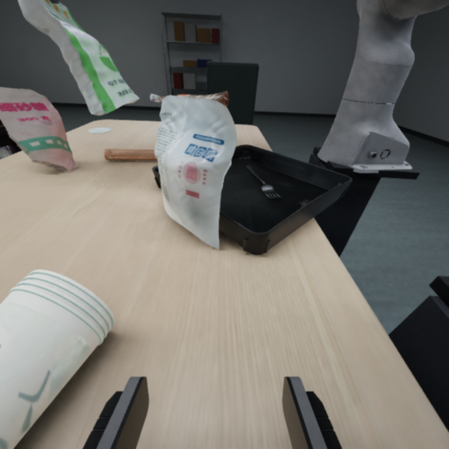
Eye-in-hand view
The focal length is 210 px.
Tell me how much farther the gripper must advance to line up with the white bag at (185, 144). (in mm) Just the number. 178
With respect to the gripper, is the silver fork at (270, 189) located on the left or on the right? right
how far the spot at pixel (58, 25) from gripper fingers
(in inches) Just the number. 16.5
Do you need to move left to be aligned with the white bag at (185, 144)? yep
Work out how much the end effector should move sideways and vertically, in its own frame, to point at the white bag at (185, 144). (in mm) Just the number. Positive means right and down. (-41, -137)
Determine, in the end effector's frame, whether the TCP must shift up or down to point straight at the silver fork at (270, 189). up
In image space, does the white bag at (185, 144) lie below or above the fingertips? above
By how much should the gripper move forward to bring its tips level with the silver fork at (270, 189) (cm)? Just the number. 33.6
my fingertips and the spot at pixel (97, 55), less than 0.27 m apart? nope
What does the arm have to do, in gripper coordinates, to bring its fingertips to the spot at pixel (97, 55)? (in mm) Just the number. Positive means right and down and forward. (-182, -272, 275)
